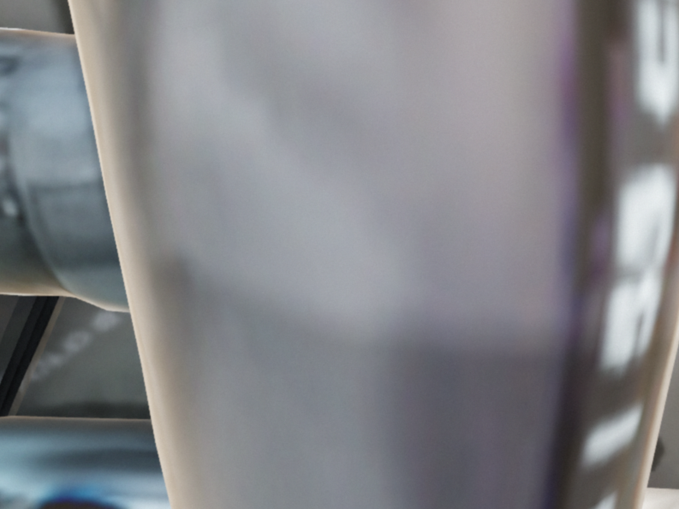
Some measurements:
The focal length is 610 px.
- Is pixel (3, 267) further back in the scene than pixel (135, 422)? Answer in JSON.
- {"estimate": false}
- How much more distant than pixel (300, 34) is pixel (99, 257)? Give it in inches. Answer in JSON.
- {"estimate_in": 2.9}
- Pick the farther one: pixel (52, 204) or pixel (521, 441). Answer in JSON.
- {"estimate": "pixel (52, 204)"}
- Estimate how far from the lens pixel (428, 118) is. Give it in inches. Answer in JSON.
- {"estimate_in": 1.4}
